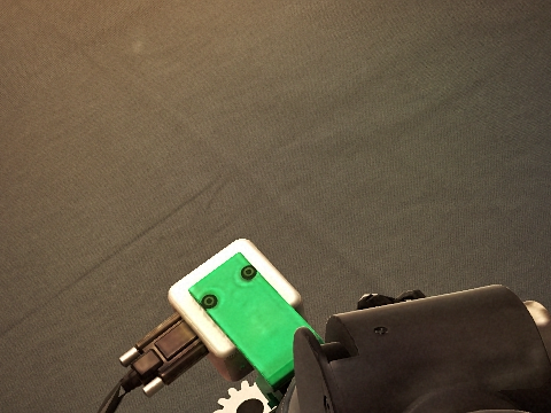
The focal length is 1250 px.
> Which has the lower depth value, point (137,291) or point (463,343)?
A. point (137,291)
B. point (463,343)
B
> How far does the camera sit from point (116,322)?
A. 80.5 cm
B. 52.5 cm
A
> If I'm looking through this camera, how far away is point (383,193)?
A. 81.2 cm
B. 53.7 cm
A
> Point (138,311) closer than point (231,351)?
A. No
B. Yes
A
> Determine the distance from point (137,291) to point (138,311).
1.8 cm
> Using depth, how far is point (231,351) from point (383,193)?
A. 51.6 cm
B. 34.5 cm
B
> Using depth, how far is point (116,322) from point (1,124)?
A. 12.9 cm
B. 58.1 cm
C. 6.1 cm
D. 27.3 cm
D
